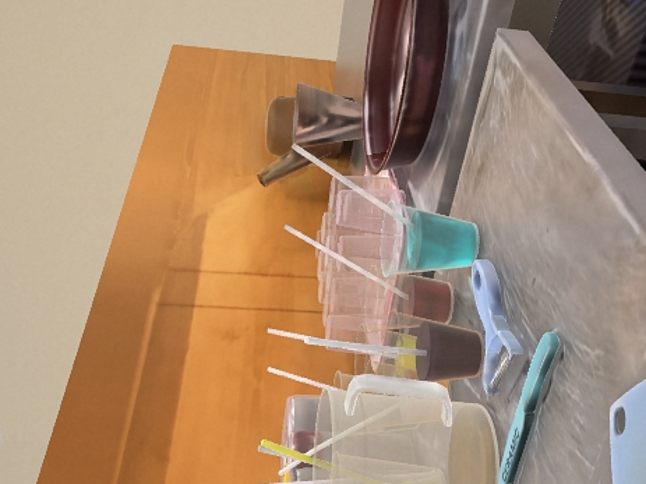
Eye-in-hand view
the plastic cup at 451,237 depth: 71 cm.
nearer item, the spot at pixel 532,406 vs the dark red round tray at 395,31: The spot at pixel 532,406.
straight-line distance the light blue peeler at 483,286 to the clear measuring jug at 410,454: 16 cm.
